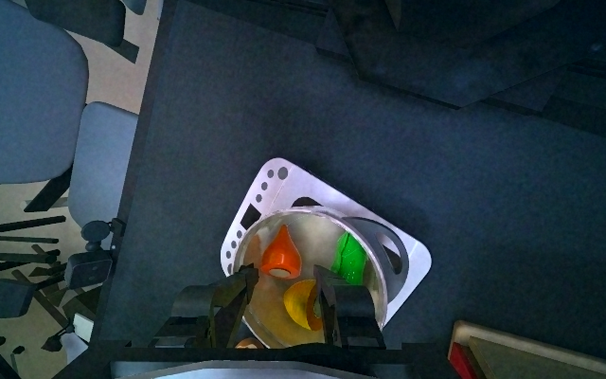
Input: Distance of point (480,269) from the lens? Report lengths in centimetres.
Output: 19.6 centimetres.
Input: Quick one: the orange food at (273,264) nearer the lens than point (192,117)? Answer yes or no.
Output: Yes.
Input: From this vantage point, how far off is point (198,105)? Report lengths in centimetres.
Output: 27.7 centimetres.
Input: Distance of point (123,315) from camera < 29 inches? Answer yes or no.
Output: Yes.
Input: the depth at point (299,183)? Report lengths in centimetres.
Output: 20.7 centimetres.
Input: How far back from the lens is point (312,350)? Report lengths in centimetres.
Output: 7.7 centimetres.
